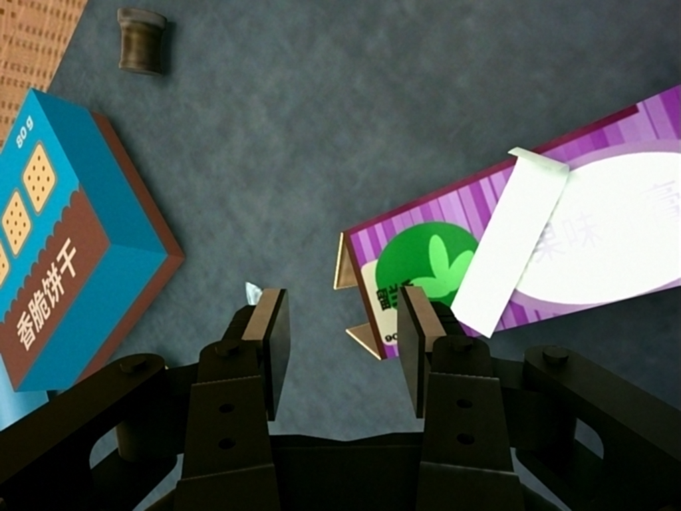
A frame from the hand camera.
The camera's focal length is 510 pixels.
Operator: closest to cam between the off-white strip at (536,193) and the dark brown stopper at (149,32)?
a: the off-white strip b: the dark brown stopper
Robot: a
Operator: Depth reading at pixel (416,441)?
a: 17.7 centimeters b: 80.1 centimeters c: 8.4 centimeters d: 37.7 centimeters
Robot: c
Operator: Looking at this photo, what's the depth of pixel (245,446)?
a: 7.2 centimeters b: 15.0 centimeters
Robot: a
